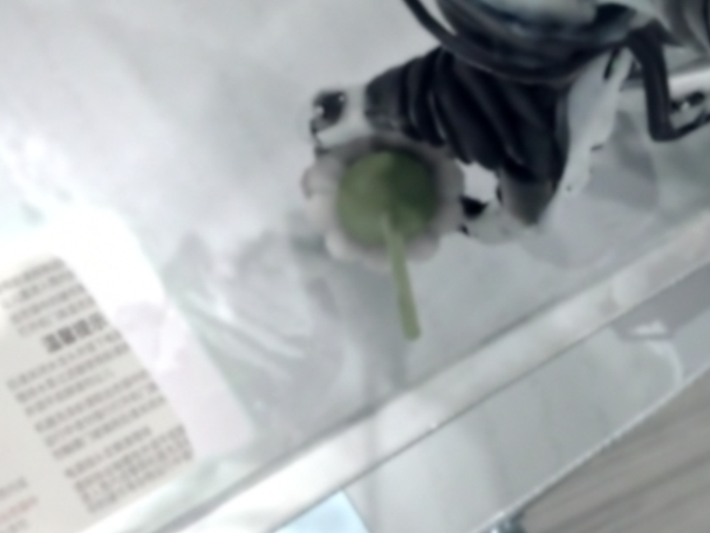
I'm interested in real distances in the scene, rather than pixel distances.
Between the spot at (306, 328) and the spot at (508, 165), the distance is 12 cm.
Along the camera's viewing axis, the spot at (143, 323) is 61 cm out.
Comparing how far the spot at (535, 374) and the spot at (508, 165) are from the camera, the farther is the spot at (535, 374).
